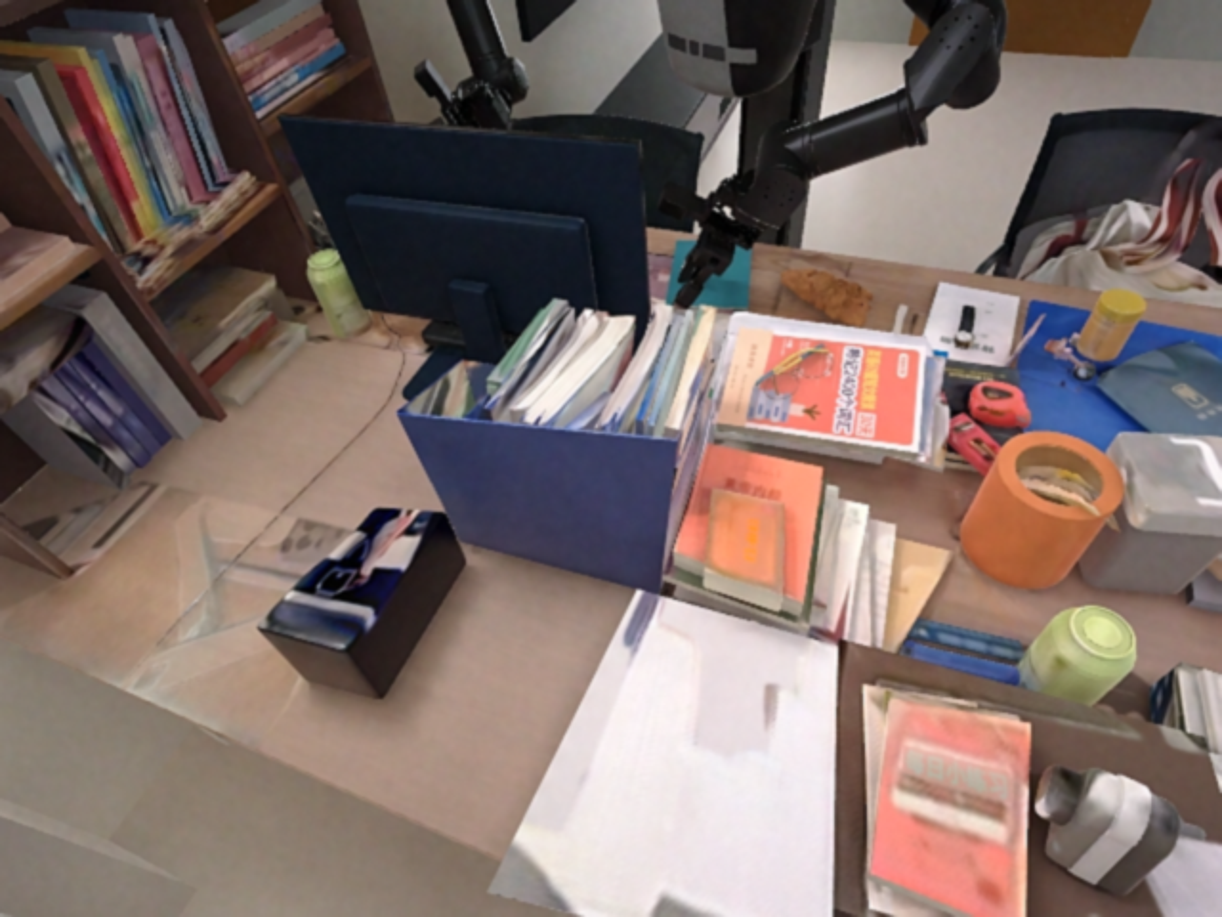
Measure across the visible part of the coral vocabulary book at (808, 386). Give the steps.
Actual size ≈ 26.1 cm
Edges: (727, 374), (922, 403)
Size in the image = √((922 - 727)² + (403 - 374)²) = 197 px
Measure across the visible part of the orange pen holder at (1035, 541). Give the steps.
Actual size ≈ 20.3 cm
Edges: (986, 574), (1086, 441)
Size in the image = √((1086 - 986)² + (574 - 441)²) = 166 px
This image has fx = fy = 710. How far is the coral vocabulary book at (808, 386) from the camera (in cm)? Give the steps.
Depth = focal length · actual size / size in the image = 710 · 26.1 / 197 = 94.1 cm
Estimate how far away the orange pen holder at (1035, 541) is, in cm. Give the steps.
Depth = focal length · actual size / size in the image = 710 · 20.3 / 166 = 86.8 cm
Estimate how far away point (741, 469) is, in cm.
89.6
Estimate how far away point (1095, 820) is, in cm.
57.6
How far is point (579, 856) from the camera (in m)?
0.65
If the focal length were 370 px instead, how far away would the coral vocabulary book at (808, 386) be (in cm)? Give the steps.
Depth = focal length · actual size / size in the image = 370 · 26.1 / 197 = 49.0 cm
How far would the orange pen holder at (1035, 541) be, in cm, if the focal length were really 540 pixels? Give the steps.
Depth = focal length · actual size / size in the image = 540 · 20.3 / 166 = 66.0 cm
